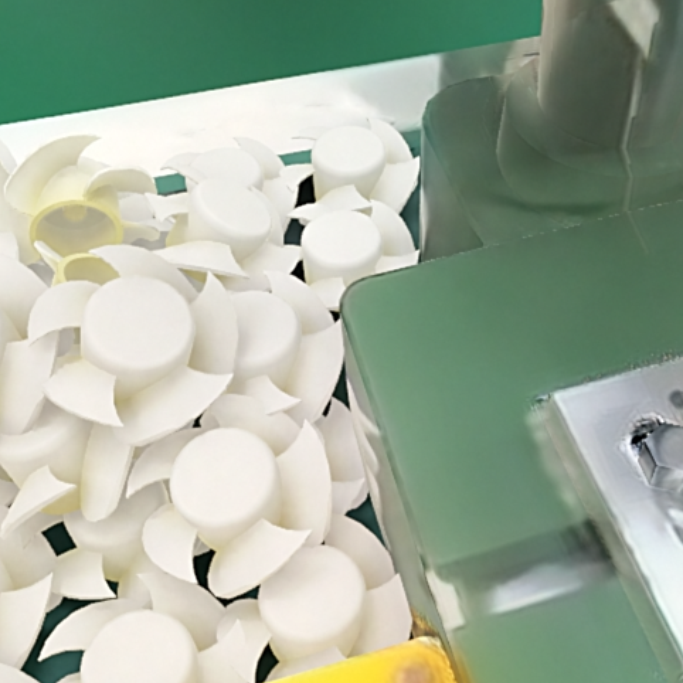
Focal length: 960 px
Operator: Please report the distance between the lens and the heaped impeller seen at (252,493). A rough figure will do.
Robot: 0.21 m.
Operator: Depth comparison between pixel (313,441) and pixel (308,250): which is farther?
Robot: Pixel (308,250).
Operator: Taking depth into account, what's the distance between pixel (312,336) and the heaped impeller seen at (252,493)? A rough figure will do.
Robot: 0.05 m.
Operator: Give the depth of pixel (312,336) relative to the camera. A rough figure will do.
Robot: 0.24 m.
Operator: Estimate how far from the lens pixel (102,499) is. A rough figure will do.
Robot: 0.22 m.
